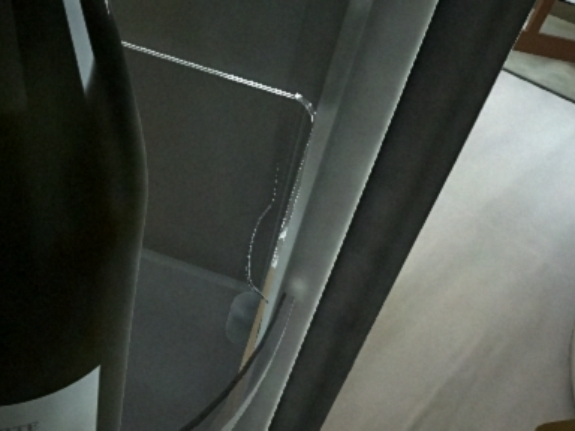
**Taking the surface at (370, 129) as the reference, how far behind it is the surface at (542, 291) in depth? Tell me briefly.**
Approximately 1.312 m.

**Which of the surface at (396, 303) and the surface at (90, 232) is at the greater distance from the camera? Tell me briefly.**
The surface at (396, 303), it's more distant.

**Let me know the depth of the surface at (382, 395). Tell me briefly.**
Roughly 1.079 m.

**So how far away from us is the surface at (340, 335) in this picture? Tell me briefly.**
The depth is 0.258 m.

**Tell me the distance from the camera to the surface at (90, 8). Tell me briefly.**
Roughly 0.105 m from the viewpoint.

